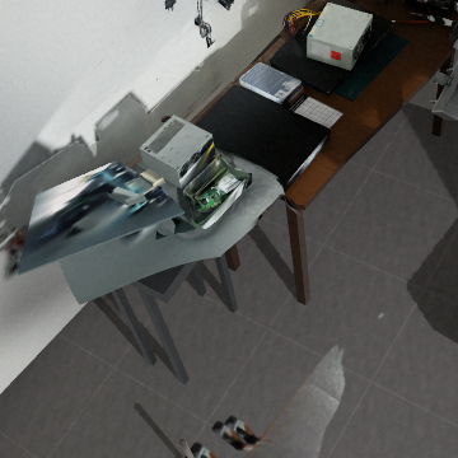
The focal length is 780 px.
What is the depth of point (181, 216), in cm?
207.0
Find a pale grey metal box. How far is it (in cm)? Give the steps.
Position in the image: (339, 27)
Opposite edges: (325, 62), (348, 7)
Size in pixels = √((348 - 325)² + (62 - 7)²) = 60 px
Actual size ≈ 17.9 cm
Depth = focal length × actual size / size in pixels = 780 × 17.9 / 60 = 232.7 cm
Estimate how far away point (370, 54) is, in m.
2.428
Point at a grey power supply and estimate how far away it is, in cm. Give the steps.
Position in the image: (177, 143)
Opposite edges: (155, 132), (202, 167)
Size in pixels = √((202 - 155)² + (167 - 132)²) = 59 px
Actual size ≈ 15.9 cm
Depth = focal length × actual size / size in pixels = 780 × 15.9 / 59 = 210.2 cm
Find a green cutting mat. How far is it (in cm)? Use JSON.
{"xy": [369, 64], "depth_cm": 240.5}
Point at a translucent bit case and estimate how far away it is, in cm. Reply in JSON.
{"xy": [265, 85], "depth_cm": 235.9}
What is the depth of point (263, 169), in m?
2.130
